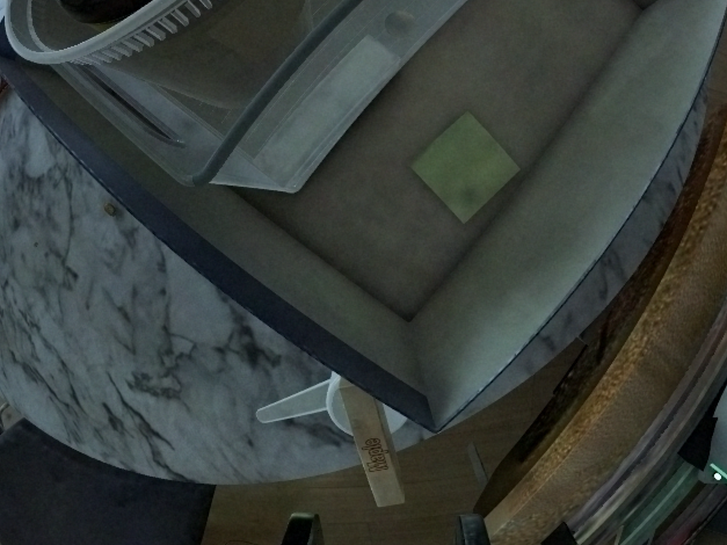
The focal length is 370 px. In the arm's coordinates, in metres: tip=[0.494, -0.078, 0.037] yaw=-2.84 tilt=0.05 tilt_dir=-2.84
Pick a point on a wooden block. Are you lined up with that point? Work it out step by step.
Wooden block: pixel (378, 445)
Spot straight below the gripper: (379, 386)
Gap right in the picture ≈ -0.002 m
Gap up in the picture ≈ -0.019 m
Picture right, in the arm's axes = (cos(yaw), sin(yaw)) = (cos(-2.84), sin(-2.84)) = (-0.955, -0.297)
Picture up, in the arm's axes = (-sin(yaw), cos(yaw)) = (0.297, -0.955)
Move = gap right × picture right + gap up × picture up = -0.002 × (-0.955, -0.297) + (-0.019) × (0.297, -0.955) = (-0.004, 0.019) m
Target = tip + move = (0.494, -0.078) + (-0.004, 0.019) = (0.490, -0.059) m
Distance to move = √((-0.004)² + 0.019²) = 0.019 m
Lined up (within 0.02 m)? 0.019 < 0.02, so yes
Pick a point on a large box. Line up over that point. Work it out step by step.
Large box: pixel (590, 31)
Spot straight below the gripper: (379, 386)
Gap right in the picture ≈ 0.147 m
Gap up in the picture ≈ 0.219 m
Picture right, in the arm's axes = (cos(yaw), sin(yaw)) = (cos(-2.84), sin(-2.84)) = (-0.955, -0.297)
Picture up, in the arm's axes = (-sin(yaw), cos(yaw)) = (0.297, -0.955)
Move = gap right × picture right + gap up × picture up = 0.147 × (-0.955, -0.297) + 0.219 × (0.297, -0.955) = (-0.075, -0.253) m
Target = tip + move = (0.494, -0.078) + (-0.075, -0.253) = (0.419, -0.331) m
Distance to move = √((-0.075)² + (-0.253)²) = 0.264 m
Lined up to begin with (within 0.02 m)? 0.264 ≥ 0.02, so no
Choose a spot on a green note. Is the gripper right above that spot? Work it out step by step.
Green note: pixel (467, 147)
Spot straight below the gripper: (379, 386)
Gap right in the picture ≈ 0.052 m
Gap up in the picture ≈ 0.123 m
Picture right, in the arm's axes = (cos(yaw), sin(yaw)) = (cos(-2.84), sin(-2.84)) = (-0.955, -0.297)
Picture up, in the arm's axes = (-sin(yaw), cos(yaw)) = (0.297, -0.955)
Move = gap right × picture right + gap up × picture up = 0.052 × (-0.955, -0.297) + 0.123 × (0.297, -0.955) = (-0.013, -0.133) m
Target = tip + move = (0.494, -0.078) + (-0.013, -0.133) = (0.481, -0.211) m
Distance to move = √((-0.013)² + (-0.133)²) = 0.134 m
Lined up (within 0.02 m)? 0.134 ≥ 0.02, so no
